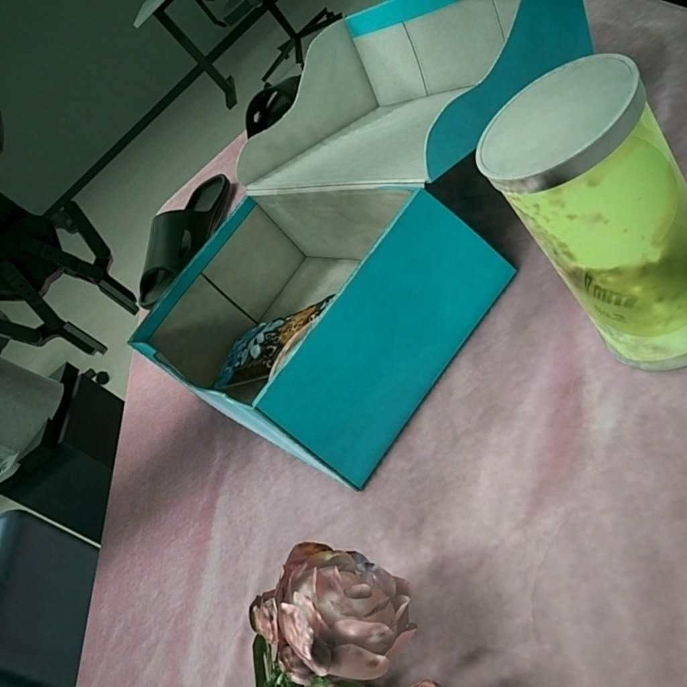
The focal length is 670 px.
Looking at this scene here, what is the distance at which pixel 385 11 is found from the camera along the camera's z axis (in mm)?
662

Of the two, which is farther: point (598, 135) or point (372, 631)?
point (372, 631)

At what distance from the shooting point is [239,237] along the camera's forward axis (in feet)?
2.228

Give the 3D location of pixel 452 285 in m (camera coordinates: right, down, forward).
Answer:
(0.077, -0.041, 0.472)

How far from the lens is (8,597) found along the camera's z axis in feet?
2.369

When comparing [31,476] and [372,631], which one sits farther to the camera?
[31,476]

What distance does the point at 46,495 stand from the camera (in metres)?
0.934

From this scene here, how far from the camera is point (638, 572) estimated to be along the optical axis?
313 millimetres

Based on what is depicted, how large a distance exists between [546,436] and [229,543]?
26.6 cm

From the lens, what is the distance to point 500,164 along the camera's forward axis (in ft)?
1.005

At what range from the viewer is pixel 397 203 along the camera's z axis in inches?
19.94

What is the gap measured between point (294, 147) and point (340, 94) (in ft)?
0.275

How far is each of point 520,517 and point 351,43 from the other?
556 mm

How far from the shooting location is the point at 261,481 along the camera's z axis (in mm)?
542

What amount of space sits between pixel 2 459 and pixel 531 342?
74.7 cm

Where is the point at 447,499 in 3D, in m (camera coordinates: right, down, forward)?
(0.064, 0.096, 0.409)

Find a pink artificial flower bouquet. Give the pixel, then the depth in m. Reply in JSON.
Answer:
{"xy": [312, 628], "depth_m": 0.295}

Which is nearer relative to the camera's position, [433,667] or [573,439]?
[433,667]
